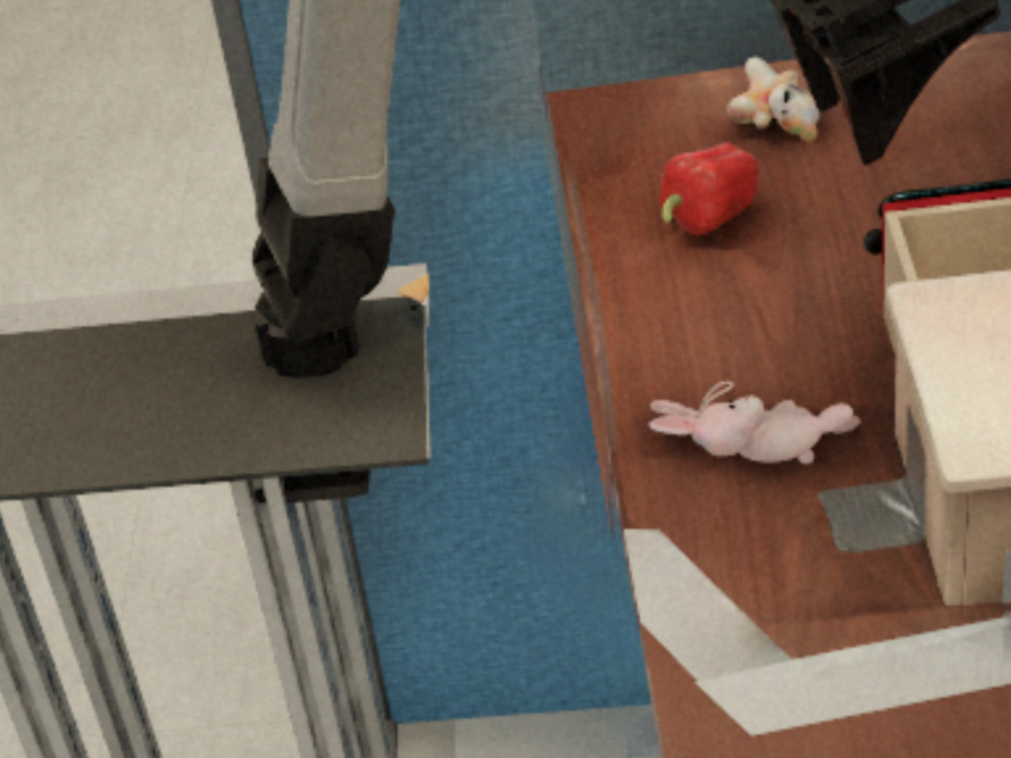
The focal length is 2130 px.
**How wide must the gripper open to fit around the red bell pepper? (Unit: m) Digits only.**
0.07

